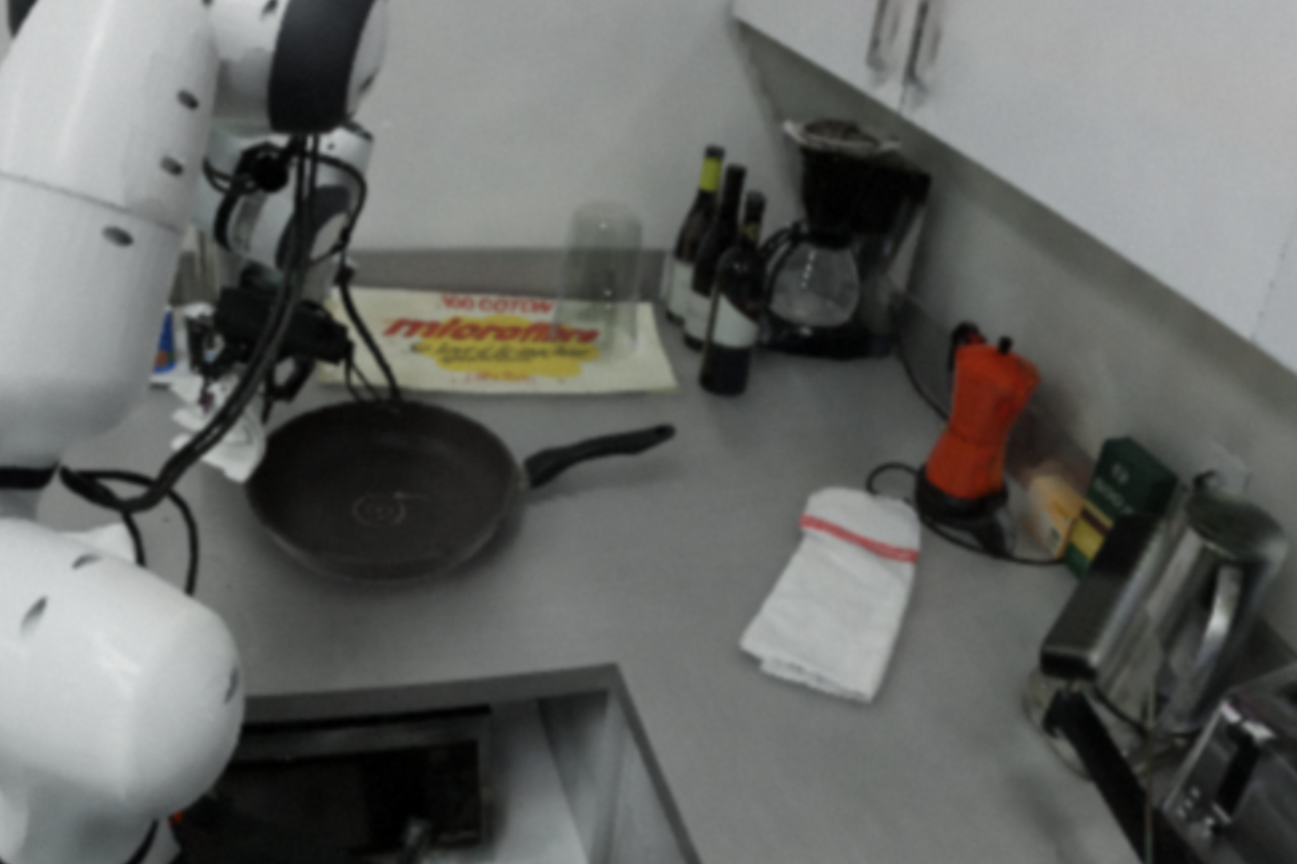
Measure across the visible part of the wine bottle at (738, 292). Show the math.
Physical span ≈ 30.2 cm
Opposite edges: (720, 395), (756, 192)
Apparent span = sqrt((756 - 720)^2 + (395 - 192)^2) = 206 px
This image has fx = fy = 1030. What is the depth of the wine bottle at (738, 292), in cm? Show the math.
Depth = focal length * physical span / apparent span = 1030 * 30.2 / 206 = 151.0 cm
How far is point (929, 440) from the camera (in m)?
1.480
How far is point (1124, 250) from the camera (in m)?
0.808
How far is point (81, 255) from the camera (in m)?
0.339
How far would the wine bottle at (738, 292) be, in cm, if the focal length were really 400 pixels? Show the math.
Depth = focal length * physical span / apparent span = 400 * 30.2 / 206 = 58.6 cm
